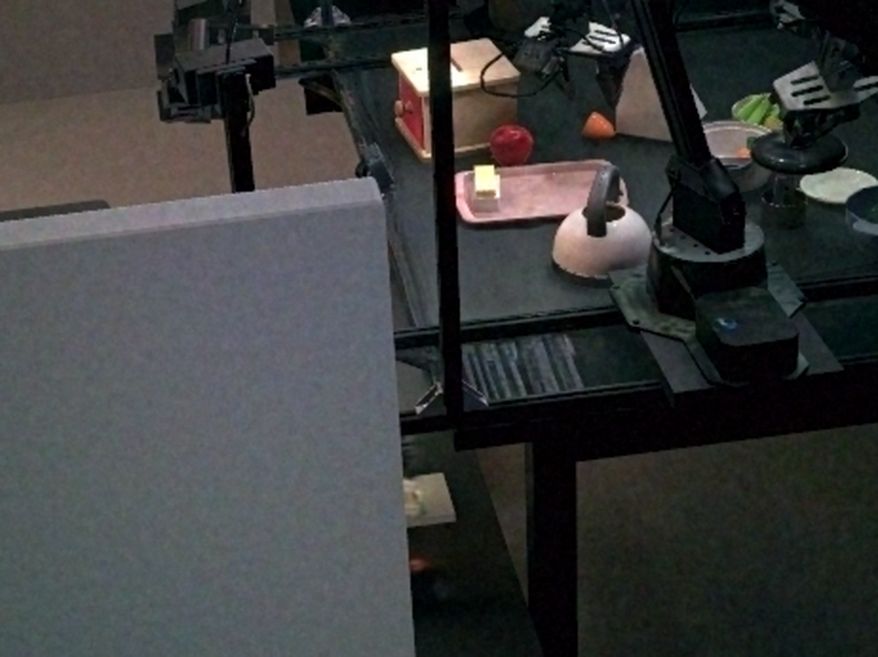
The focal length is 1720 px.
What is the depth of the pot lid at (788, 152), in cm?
202.1
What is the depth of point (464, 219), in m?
2.25
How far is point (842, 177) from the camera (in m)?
2.27
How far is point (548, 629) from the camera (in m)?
2.04
